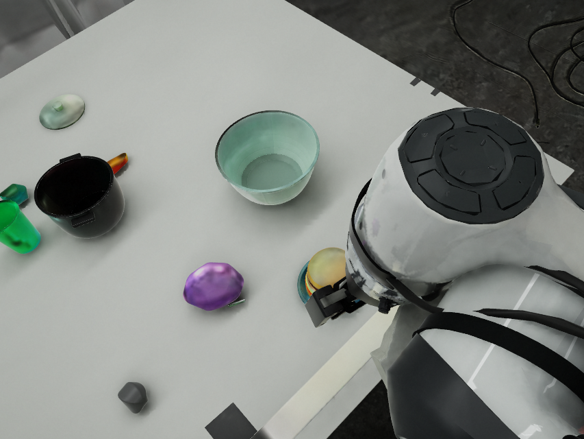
Q: What's the z-distance of the purple toy fruit seen at (209, 292) from the camera?
A: 632 mm
Q: Say whether the pale green lid seen at (74, 108) is located less than 2000 mm from the camera that shot this. Yes or no?
A: yes
Q: Find the distance between the teal toy seen at (13, 195) and the camera.
A: 781 mm
Q: Say the depth of the green cup seen at (16, 233).
A: 707 mm
